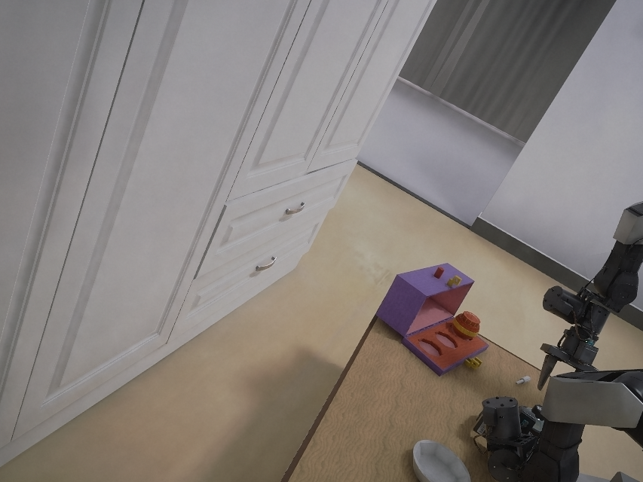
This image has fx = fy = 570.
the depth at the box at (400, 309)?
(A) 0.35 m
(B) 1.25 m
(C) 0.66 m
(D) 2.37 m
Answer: (B) 1.25 m
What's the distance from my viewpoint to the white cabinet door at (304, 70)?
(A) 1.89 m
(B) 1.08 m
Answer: (B) 1.08 m
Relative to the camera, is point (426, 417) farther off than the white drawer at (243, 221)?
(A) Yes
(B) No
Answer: (B) No
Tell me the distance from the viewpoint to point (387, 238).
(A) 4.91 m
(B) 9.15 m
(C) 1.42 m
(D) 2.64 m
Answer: (D) 2.64 m
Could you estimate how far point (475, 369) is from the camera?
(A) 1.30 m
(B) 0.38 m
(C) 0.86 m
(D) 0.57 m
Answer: (A) 1.30 m
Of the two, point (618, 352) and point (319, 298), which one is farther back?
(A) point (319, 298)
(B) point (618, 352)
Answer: (B) point (618, 352)
